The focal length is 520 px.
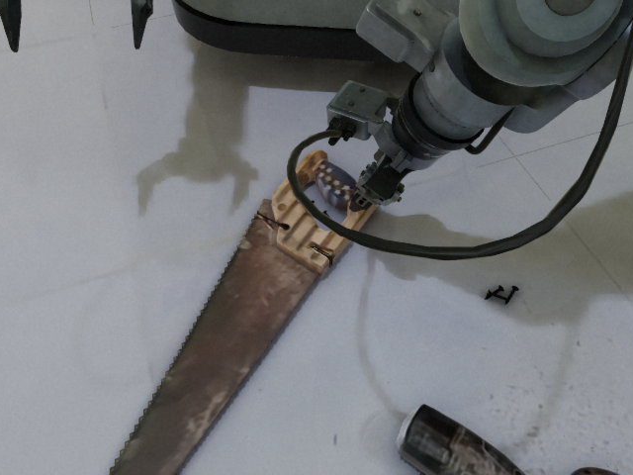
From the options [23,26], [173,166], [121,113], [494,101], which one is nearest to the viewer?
[494,101]

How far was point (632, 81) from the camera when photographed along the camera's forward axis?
0.765m

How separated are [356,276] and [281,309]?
9.5 cm

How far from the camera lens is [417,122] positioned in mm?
388

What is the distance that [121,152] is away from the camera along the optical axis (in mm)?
700

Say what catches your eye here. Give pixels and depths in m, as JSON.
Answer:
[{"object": "hand saw", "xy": [260, 280], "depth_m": 0.566}]

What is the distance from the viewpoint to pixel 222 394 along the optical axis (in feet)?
1.627

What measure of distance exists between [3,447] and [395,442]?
36.5 centimetres

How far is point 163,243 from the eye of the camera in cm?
61.1

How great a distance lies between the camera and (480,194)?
0.645m

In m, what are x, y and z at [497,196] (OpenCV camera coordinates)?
(0.224, -0.051, 0.643)

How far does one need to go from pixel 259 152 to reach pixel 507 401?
425 millimetres

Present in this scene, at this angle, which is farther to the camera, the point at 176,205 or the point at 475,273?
the point at 176,205

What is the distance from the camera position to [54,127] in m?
0.733

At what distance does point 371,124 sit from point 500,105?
121mm

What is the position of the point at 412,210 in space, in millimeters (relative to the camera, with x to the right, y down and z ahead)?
(118, -33, 633)

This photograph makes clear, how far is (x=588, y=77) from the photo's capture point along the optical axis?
0.976 ft

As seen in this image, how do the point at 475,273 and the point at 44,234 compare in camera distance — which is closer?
the point at 475,273
